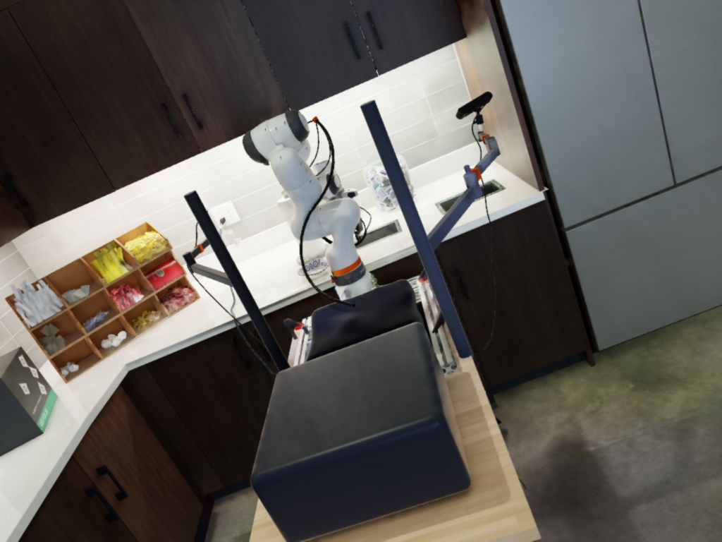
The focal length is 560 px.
**Question:** Do you think the cabinet door at pixel (114, 122) or the case at pixel (356, 436) is closer to the camera?
**Answer:** case

**Question:** Do you think the spot at (448, 515) or the spot at (479, 116) is closer to the camera?
**Answer:** spot at (448, 515)

**Question:** Do you think the spot at (249, 147) or the spot at (634, 400) is closer to the camera?
**Answer:** spot at (249, 147)

**Question:** Do you think the spot at (398, 341) or the spot at (263, 169) is closer to the camera?
**Answer:** spot at (398, 341)

**Question:** distance the case at pixel (356, 436) and the cabinet door at pixel (114, 122)
I need it in metres. Leave out the unit.
**Answer:** 1.89

